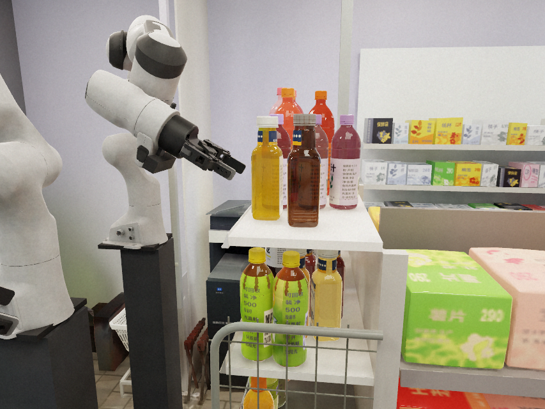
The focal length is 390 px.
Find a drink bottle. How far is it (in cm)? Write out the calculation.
Position in the image: (297, 291)
Edge pixels: (272, 296), (308, 296)
Apparent size = 308 - 272 = 36 px
True size ≈ 6.4 cm
Depth = focal length * true size / apparent size = 390 * 6.4 / 36 = 69.3 cm
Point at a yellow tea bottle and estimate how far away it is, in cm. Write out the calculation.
Position in the image: (268, 163)
Edge pixels: (267, 127), (267, 220)
Apparent size = 220 - 127 = 93 px
True size ≈ 17.8 cm
Depth = focal length * true size / apparent size = 390 * 17.8 / 93 = 74.6 cm
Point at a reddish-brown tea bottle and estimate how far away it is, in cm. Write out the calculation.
Position in the image: (304, 198)
Edge pixels: (303, 126), (303, 227)
Apparent size = 227 - 126 = 101 px
True size ≈ 18.1 cm
Depth = focal length * true size / apparent size = 390 * 18.1 / 101 = 69.9 cm
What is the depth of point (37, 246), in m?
0.798
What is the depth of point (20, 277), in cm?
79.5
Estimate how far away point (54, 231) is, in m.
0.836
